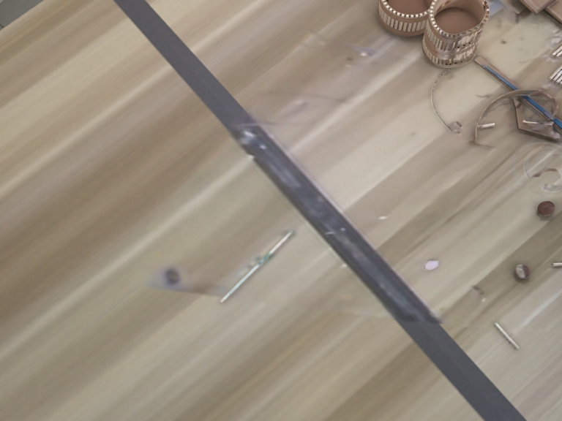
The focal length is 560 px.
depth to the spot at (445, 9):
0.985 meters
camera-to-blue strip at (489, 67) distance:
0.996 meters
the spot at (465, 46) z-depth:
0.959 meters
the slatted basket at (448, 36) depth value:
0.929 meters
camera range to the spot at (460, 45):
0.955 meters
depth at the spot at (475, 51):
1.004 meters
